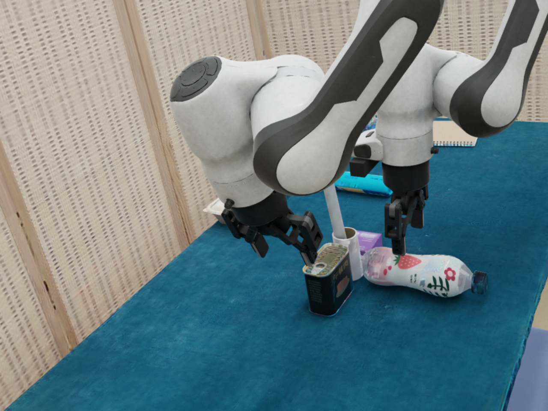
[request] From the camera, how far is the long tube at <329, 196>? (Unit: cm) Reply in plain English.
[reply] I'd say 108.0 centimetres.
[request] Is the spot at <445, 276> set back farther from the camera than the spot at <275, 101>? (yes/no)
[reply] Yes.
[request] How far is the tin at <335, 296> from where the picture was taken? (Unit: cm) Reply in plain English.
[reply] 105.8 centimetres, roughly.
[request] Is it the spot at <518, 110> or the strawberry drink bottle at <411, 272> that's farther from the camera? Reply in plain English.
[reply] The strawberry drink bottle at <411, 272> is the more distant one.
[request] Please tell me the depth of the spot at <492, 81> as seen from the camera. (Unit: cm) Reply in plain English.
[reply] Approximately 83.9 centimetres.
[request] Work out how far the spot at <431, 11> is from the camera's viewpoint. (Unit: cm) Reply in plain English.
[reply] Its depth is about 56.0 centimetres.
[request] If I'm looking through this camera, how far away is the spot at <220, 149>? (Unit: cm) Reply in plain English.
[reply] 70.3 centimetres.
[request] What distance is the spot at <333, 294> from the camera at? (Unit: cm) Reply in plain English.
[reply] I'd say 105.1 centimetres.
